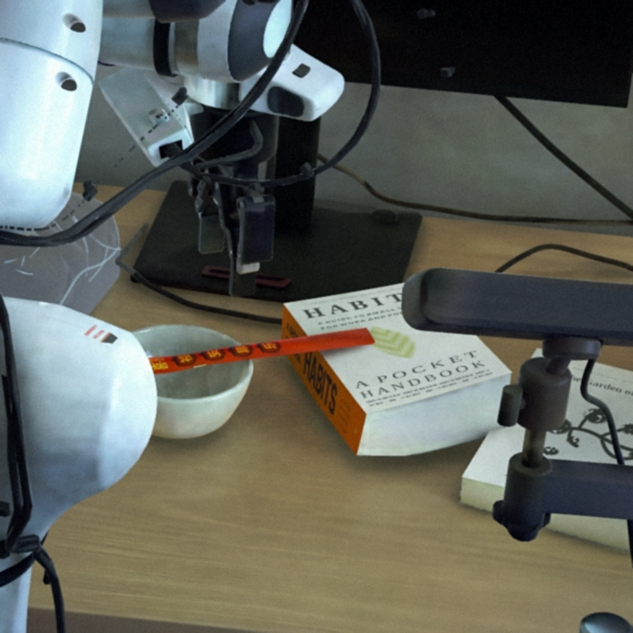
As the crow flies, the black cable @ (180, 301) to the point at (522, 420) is 1.16 m.
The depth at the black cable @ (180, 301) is 2.46 m.
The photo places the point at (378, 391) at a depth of 2.23 m.
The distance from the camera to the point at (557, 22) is 2.36 m.
